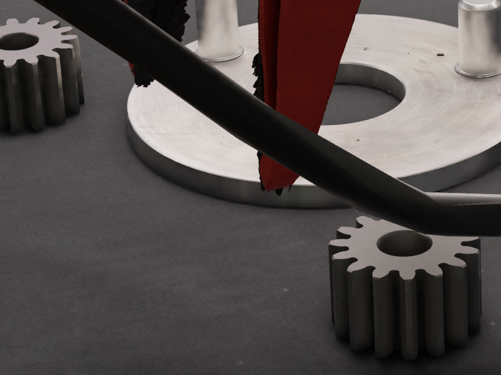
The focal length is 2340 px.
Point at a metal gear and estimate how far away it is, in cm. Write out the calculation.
Pixel: (407, 283)
Endpoints: (330, 287), (481, 287)
Apparent size = 481 − 330 = 151 px
Physical size ≈ 4.2 cm
Distance from the camera = focal length × physical size / apparent size = 2340 × 4.2 / 151 = 65.1 cm
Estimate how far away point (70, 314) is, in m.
0.680
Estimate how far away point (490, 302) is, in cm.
67.1
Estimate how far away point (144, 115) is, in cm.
78.1
